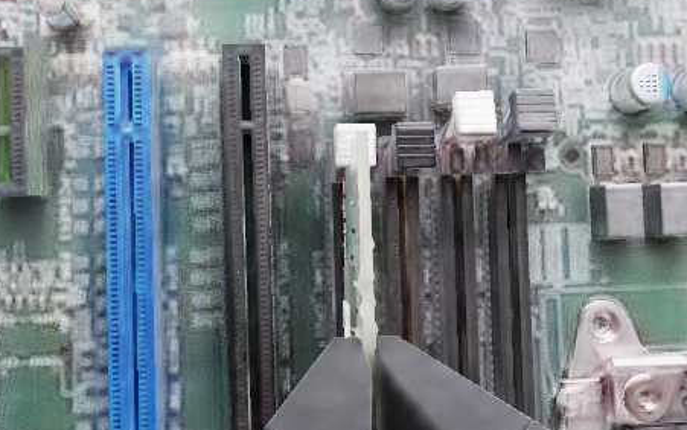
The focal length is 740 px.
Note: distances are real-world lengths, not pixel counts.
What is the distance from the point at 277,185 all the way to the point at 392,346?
0.046m

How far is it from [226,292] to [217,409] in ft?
0.070

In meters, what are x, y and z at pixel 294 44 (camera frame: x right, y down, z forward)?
(-0.009, -0.032, 0.137)

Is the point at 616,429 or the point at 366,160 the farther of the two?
the point at 616,429

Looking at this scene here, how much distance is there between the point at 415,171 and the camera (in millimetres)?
128

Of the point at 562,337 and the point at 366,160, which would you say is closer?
the point at 366,160

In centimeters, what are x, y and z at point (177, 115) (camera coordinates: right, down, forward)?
(-3.1, -1.8, 13.4)

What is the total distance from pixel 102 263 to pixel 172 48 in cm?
4.2

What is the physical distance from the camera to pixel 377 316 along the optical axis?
0.455ft

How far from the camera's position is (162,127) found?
134 mm

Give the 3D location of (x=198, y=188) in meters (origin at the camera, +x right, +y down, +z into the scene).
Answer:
(-0.027, -0.005, 0.135)

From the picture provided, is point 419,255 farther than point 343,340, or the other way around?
point 419,255

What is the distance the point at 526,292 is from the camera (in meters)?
0.137

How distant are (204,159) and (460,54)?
52 millimetres

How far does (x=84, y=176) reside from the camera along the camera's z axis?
132 mm

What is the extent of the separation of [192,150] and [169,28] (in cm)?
2.3

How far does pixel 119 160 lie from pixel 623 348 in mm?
99

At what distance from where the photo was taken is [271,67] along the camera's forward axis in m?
0.136

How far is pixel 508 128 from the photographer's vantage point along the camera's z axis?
0.423 feet

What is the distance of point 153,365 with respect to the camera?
124 mm

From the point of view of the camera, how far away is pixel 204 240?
0.135 metres
